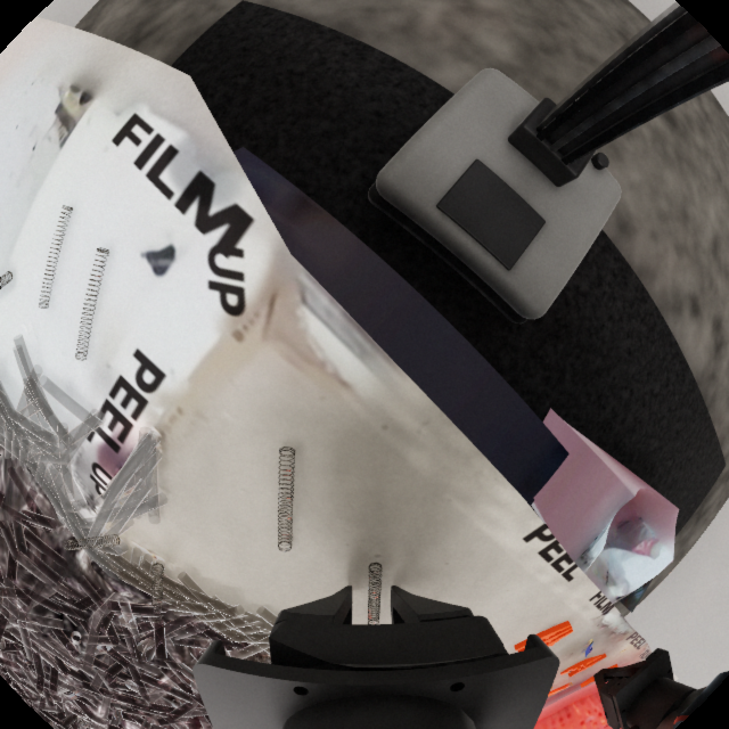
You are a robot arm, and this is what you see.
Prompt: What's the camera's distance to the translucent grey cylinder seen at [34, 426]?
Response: 4.8in

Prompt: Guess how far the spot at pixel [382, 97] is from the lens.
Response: 27.9in

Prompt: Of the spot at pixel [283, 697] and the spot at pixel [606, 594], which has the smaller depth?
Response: the spot at pixel [283, 697]

